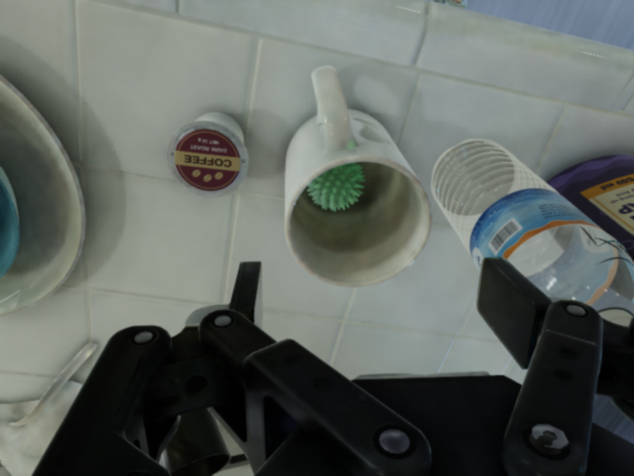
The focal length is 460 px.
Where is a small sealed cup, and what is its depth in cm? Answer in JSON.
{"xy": [216, 171], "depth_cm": 29.2}
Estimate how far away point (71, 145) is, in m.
0.325
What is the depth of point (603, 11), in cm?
114.9
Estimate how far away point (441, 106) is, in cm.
32.6
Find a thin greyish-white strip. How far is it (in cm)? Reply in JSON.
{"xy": [87, 349], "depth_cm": 41.3}
